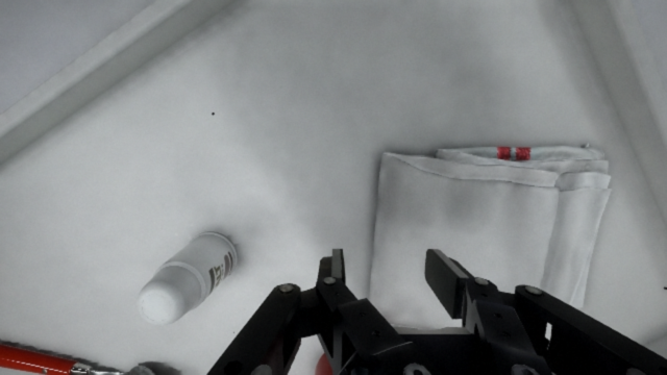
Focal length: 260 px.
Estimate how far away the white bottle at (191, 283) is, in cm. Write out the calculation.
Physical span: about 3.7 cm
Edges: (167, 259), (206, 298)
Span in pixels = sqrt((206 - 167)^2 + (298 - 259)^2) = 55 px
Distance from the camera = focal length * physical span / span in pixels = 260 * 3.7 / 55 = 17.5 cm
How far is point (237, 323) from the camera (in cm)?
23.0
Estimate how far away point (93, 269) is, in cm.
22.4
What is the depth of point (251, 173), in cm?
20.9
